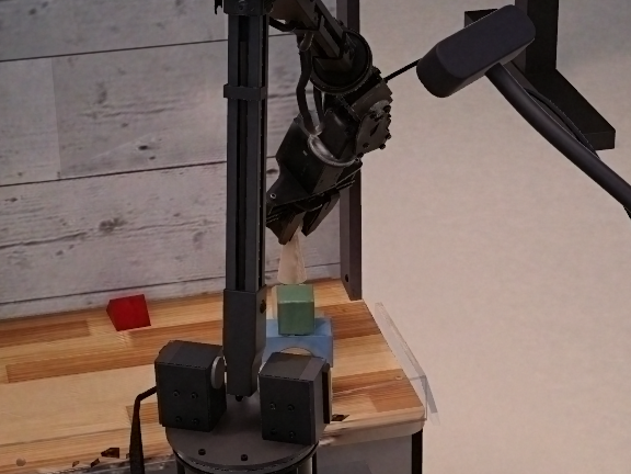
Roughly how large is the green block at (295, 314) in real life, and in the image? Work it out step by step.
Actual size: about 3.8 cm
Opposite edges: (294, 285), (296, 334)
Apparent size = sqrt((296 - 294)^2 + (334 - 285)^2) = 49 px
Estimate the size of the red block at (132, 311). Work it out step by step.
Actual size: about 3.2 cm
Opposite edges: (109, 316), (147, 309)
Apparent size = sqrt((147 - 109)^2 + (316 - 309)^2) = 39 px
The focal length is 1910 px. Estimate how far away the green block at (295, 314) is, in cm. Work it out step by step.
Depth = focal length * actual size / apparent size = 1910 * 3.8 / 49 = 148.1 cm
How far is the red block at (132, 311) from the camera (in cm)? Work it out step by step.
Depth = focal length * actual size / apparent size = 1910 * 3.2 / 39 = 156.7 cm
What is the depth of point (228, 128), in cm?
116.5
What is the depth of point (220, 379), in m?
1.22
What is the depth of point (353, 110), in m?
1.40
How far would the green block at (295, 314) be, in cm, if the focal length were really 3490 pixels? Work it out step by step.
Depth = focal length * actual size / apparent size = 3490 * 3.8 / 49 = 270.7 cm
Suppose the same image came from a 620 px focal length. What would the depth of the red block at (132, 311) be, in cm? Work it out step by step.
Depth = focal length * actual size / apparent size = 620 * 3.2 / 39 = 50.9 cm
